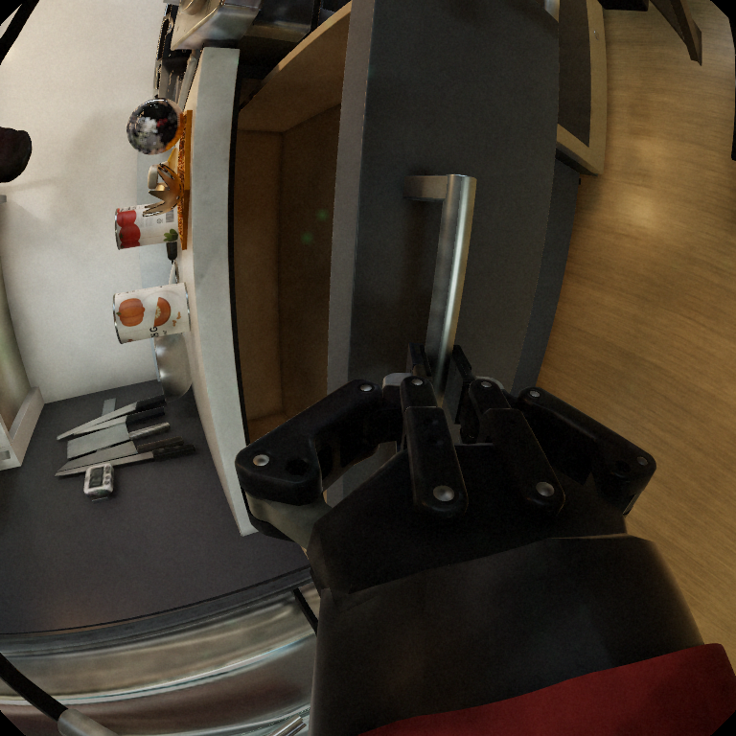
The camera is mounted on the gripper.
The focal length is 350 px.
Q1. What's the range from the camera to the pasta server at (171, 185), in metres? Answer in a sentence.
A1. The camera is separated from the pasta server at (171, 185) by 0.273 m.

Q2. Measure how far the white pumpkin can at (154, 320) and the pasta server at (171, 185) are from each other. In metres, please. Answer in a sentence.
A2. The segment joining the white pumpkin can at (154, 320) and the pasta server at (171, 185) has a length of 0.206 m.

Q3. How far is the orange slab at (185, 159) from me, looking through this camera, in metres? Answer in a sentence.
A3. Measured from the camera, the orange slab at (185, 159) is 0.272 m away.

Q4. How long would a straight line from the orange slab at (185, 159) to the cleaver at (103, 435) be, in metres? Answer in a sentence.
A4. Going straight from the orange slab at (185, 159) to the cleaver at (103, 435) covers 0.698 m.

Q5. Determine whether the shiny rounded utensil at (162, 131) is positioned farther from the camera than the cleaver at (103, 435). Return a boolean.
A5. False

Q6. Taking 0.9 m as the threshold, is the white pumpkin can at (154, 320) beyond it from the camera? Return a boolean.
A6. False

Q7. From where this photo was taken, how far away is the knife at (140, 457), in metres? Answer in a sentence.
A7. Seen from the camera, the knife at (140, 457) lies at a depth of 0.617 m.

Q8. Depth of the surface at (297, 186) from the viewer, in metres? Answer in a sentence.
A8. The photo places the surface at (297, 186) at a depth of 0.504 m.

